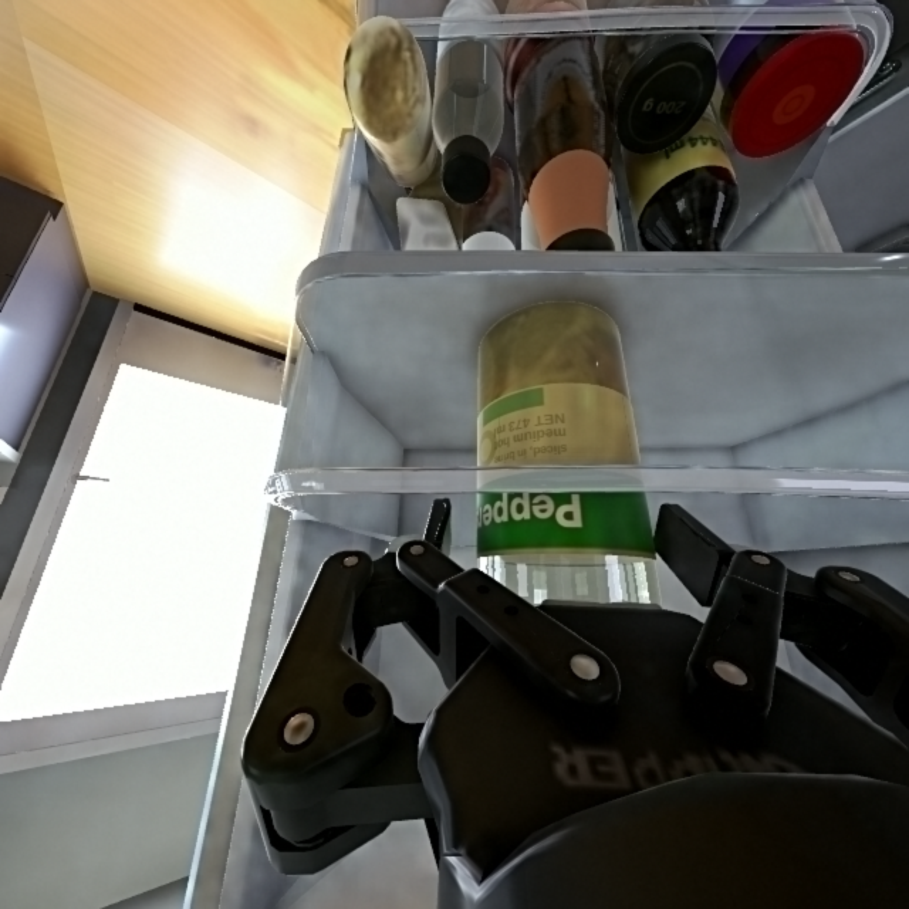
Prompt: How far forward of the tool tip is the dark sauce bottle at <546, 85>, along the tool axis?
A) 5 cm
B) 2 cm
C) 25 cm
D) 12 cm
Response: D) 12 cm

Prompt: Which way should you move, and how far in each direction, so you point directly at the dark sauce bottle at <546, 85>?
A) right 1 cm, down 22 cm
B) right 1 cm, up 22 cm
Response: B) right 1 cm, up 22 cm

Prompt: Which one is closer to the fingertips here, the condiment container at <388, 64> or the bottle at <465, 148>?
A) the bottle
B) the condiment container
Response: A) the bottle

Prompt: How far must the fingertips go to be at the spot at pixel <814, 679>?
A) 57 cm
B) 26 cm
Response: B) 26 cm

Prompt: What's the straight-line gap from fingertip to the spot at pixel <729, 223>?
A) 16 cm
B) 25 cm
Response: B) 25 cm

Prompt: For the next grasp on the spot at pixel <426, 210>, shift left or shift right?
A) right
B) left
Response: B) left

